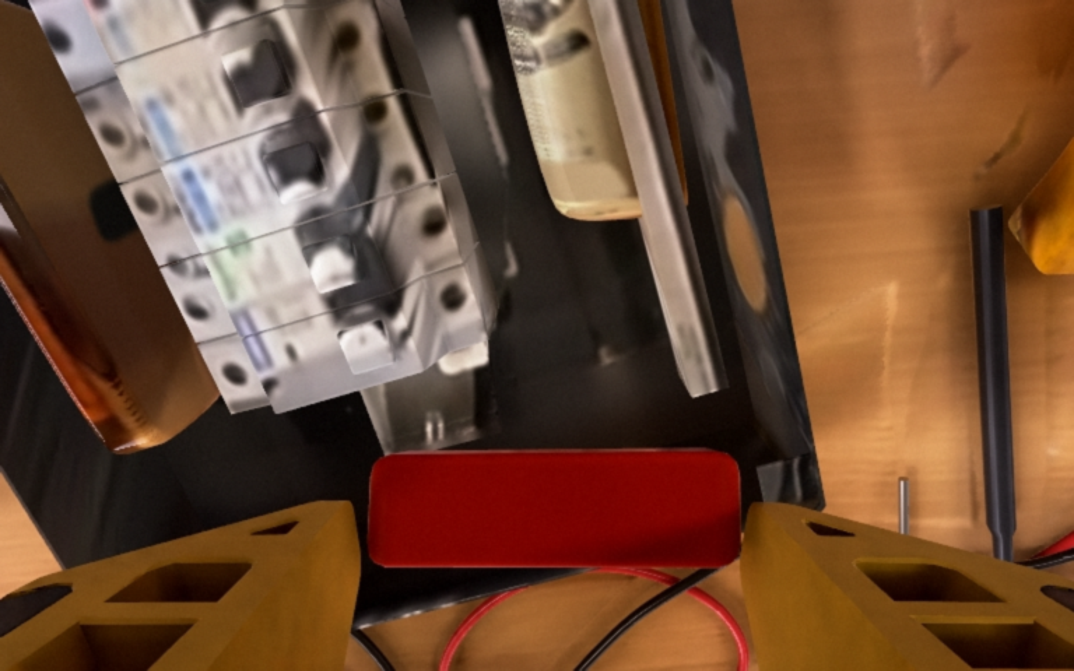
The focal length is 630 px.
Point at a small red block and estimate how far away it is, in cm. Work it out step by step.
Location: (547, 502)
Opposite edges: (369, 507), (740, 507)
Size in pixels = 740 - 369 = 371 px
Physical size ≈ 5.3 cm
Distance = focal length × physical size / size in pixels = 630 × 5.3 / 371 = 9.0 cm
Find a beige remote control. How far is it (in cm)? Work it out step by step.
Location: (560, 92)
Opposite edges: (527, 120), (612, 97)
Size in pixels = √((612 - 527)² + (120 - 97)²) = 88 px
Physical size ≈ 2.5 cm
Distance = focal length × physical size / size in pixels = 630 × 2.5 / 88 = 17.9 cm
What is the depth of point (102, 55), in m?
0.151
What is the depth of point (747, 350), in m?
0.210
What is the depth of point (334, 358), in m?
0.164
